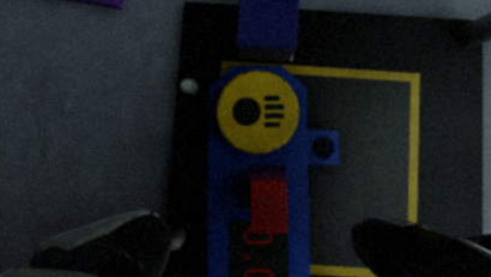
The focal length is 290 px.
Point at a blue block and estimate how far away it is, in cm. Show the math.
Pixel: (261, 24)
Edges: (237, 19), (297, 23)
Apparent size = √((297 − 237)² + (23 − 19)²) = 60 px
Physical size ≈ 2.8 cm
Depth = focal length × physical size ÷ apparent size = 290 × 2.8 ÷ 60 = 13.5 cm
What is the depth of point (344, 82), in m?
0.161
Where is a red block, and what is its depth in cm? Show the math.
Pixel: (268, 182)
Edges: (250, 200), (287, 200)
Apparent size = 287 − 250 = 37 px
Physical size ≈ 1.4 cm
Depth = focal length × physical size ÷ apparent size = 290 × 1.4 ÷ 37 = 11.0 cm
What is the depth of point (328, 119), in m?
0.159
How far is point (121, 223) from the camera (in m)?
0.095
